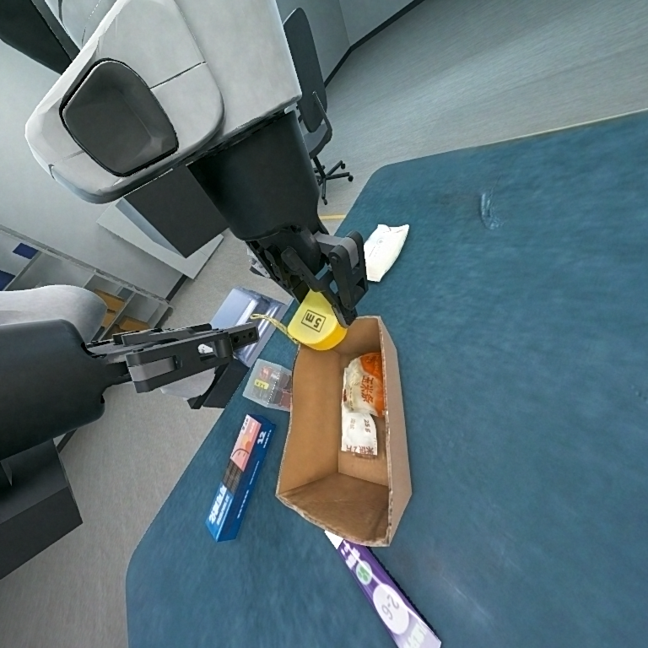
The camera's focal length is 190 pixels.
Q1. Is the toothpaste tube at <373, 574> nearer to the point the photo was taken from than the biscuit box at <249, 456>?
A1. Yes

Q2. Report the point-to-point distance between the yellow tape measure at <308, 327> and point <641, 552>. Use centimeters. A rough figure will do.
A2. Approx. 40 centimeters

Q3. Checking: how far is the biscuit box at <249, 456> from the white wet wipes pack at <378, 252> (centimeters)? A rough figure will do.
A3. Approx. 55 centimeters

Q4. How far off is the yellow tape measure at <308, 327> from whoever took this picture (centimeters)? A rough figure will do.
A4. Approx. 22 centimeters

Q5. How far from the camera would you say the white wet wipes pack at <378, 252> is (centimeters)? A rough figure will do.
A5. Approx. 48 centimeters

